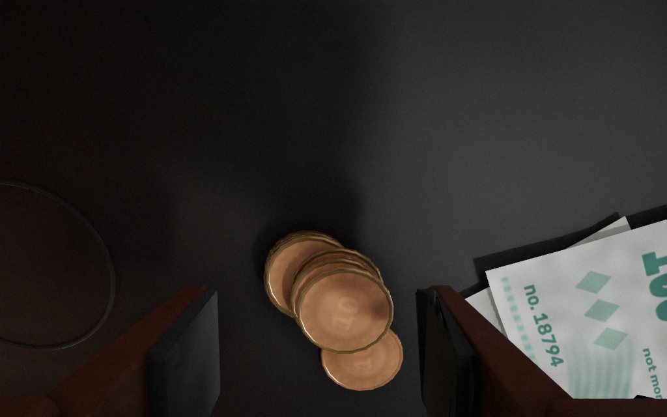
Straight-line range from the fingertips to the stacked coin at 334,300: 2.0 centimetres.
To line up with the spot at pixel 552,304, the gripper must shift right.
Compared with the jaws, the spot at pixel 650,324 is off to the right.
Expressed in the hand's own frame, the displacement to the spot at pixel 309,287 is 0.3 centimetres left, 0.7 centimetres up and 1.9 centimetres forward.
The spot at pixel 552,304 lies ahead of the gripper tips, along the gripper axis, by 3.4 centimetres.
